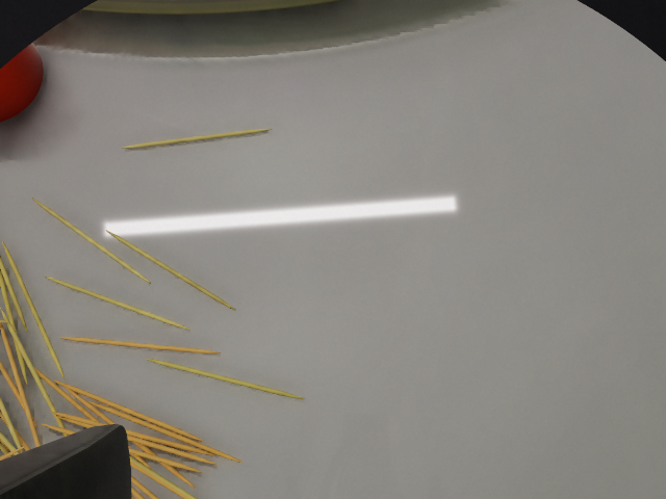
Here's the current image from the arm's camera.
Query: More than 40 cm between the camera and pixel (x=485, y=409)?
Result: No.
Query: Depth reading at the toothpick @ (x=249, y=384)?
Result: 29.1 cm.
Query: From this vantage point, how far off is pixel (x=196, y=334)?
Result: 29.9 cm.
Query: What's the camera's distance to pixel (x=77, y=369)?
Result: 29.6 cm.
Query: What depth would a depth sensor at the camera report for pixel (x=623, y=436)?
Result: 28.5 cm.
